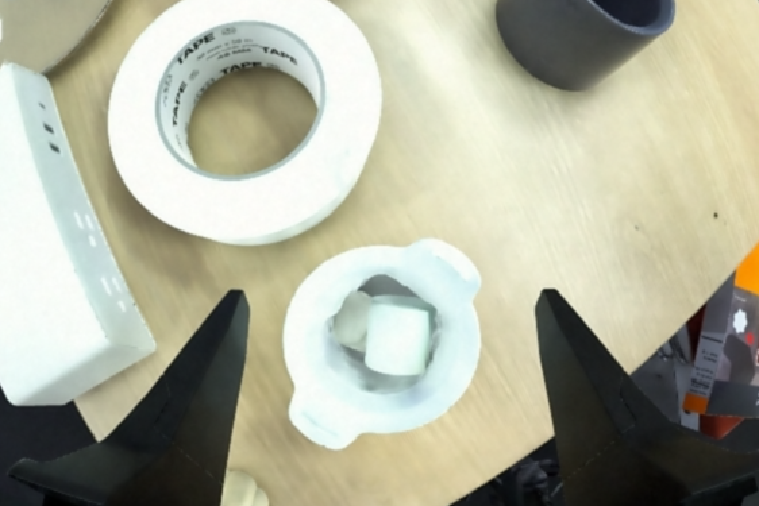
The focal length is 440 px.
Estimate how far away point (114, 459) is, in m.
0.069
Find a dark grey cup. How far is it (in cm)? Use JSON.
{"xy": [586, 8], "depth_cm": 18.9}
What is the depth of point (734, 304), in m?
0.439
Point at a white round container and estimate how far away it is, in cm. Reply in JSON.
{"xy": [323, 414], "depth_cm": 16.7}
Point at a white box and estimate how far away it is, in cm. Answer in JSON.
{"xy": [38, 199], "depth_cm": 16.5}
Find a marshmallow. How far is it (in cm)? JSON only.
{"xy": [413, 317], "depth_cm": 17.7}
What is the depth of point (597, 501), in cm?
8.6
